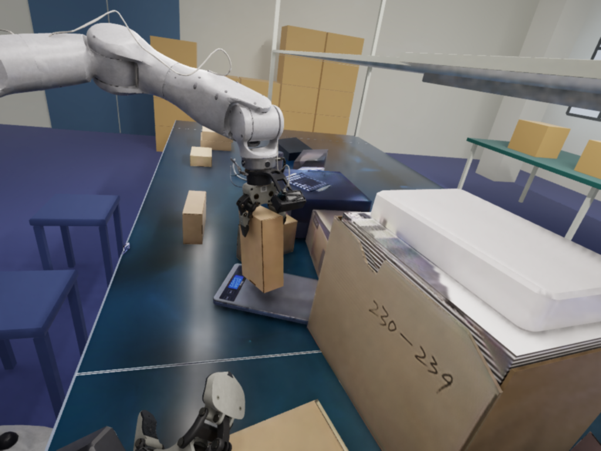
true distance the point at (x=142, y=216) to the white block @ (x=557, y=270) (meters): 1.192
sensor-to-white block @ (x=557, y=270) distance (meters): 0.443
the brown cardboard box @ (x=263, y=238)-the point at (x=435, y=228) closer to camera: point at (x=435, y=228)
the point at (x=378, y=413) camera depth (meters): 0.575
